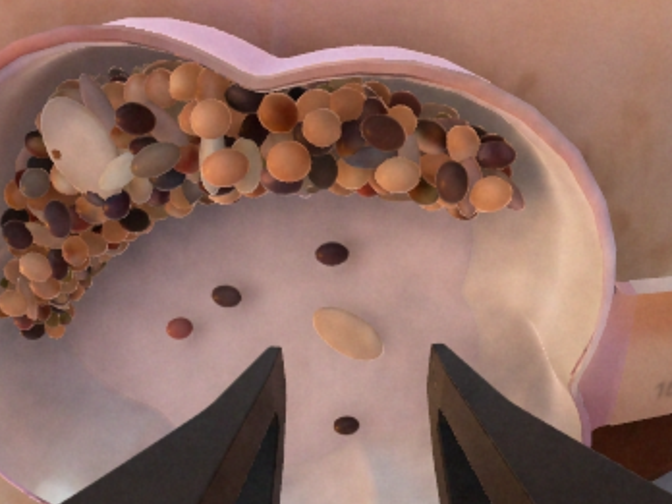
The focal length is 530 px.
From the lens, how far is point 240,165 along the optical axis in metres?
0.082

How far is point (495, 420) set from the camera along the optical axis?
0.240 ft

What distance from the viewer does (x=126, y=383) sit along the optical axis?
138 mm

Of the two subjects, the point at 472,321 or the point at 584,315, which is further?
the point at 472,321

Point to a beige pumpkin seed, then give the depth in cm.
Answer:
[338,325], 12.2 cm

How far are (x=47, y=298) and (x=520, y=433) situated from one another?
0.093m

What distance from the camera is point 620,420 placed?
0.296ft

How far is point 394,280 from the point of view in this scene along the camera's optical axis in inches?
4.68

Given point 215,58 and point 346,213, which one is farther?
point 346,213

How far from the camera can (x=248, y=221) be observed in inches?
4.43

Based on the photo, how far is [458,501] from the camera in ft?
0.304

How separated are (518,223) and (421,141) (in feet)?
0.115

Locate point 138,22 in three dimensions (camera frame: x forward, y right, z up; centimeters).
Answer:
(7.4, -3.2, 3.6)

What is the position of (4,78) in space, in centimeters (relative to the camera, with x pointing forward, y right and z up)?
(6.6, -5.0, 2.6)

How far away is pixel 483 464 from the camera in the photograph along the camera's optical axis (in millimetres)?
70

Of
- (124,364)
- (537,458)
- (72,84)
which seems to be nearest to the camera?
(537,458)

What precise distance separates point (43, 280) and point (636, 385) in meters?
0.117
